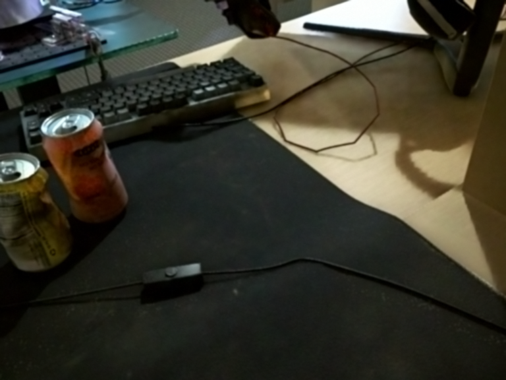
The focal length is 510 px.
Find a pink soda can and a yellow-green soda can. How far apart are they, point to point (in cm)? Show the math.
Pink soda can: pixel (95, 182), depth ≈ 54.8 cm
Yellow-green soda can: pixel (45, 233), depth ≈ 50.9 cm
Gap across the image ≈ 6.4 cm
Depth gap = 54.8 − 50.9 = 3.9 cm
Distance = √(gap across the image² + depth gap²) = √(6.4² + 3.9²) = 7.5 cm
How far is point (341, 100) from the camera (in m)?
0.794
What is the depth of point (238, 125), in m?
0.744
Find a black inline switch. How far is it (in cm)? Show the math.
Pixel: (157, 277)
Edges: (171, 267), (174, 289)
Size in the image = √((174 − 171)² + (289 − 267)²) = 22 px
Real size ≈ 2.2 cm
Distance from the camera = focal length × real size / size in the image = 510 × 2.2 / 22 = 51.0 cm
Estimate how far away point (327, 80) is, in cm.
84.7
